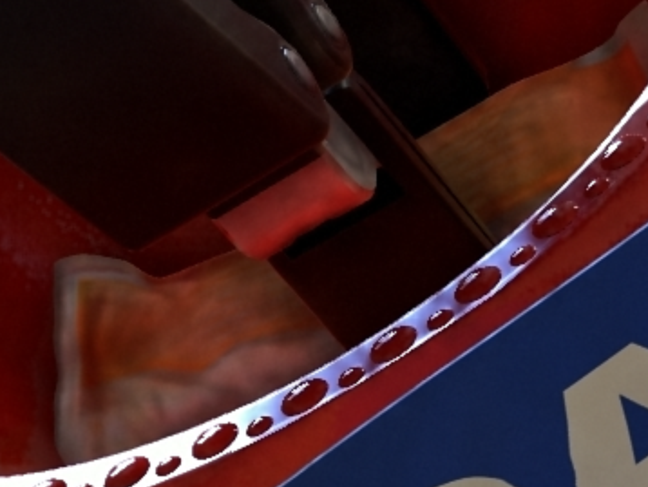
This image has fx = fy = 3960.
What's the range from the camera to the spot at (248, 433) (centimetres)? Answer in JSON. Answer: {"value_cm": 40.4}
Along the viewing direction, how far away is the spot at (140, 453) (centimetres)? Answer in JSON. Answer: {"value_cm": 41.3}
Quick one: depth of the spot at (29, 78) (centimetres)? Answer in JSON. Answer: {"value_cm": 40.4}
Does the camera see the spot at (543, 306) at a greater distance than the spot at (326, 305)? Answer in JSON. Answer: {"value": false}
What depth would a depth sensor at the camera report for the spot at (531, 473) (centimetres)? Answer in JSON. Answer: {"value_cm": 21.9}
Give the depth of the spot at (384, 38) relative to the camera. In centimetres, please. Answer in JSON. Answer: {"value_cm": 49.6}
What's the spatial distance between the spot at (384, 38) and the spot at (140, 453) (centimetres)? Answer in JSON. Answer: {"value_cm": 9.9}
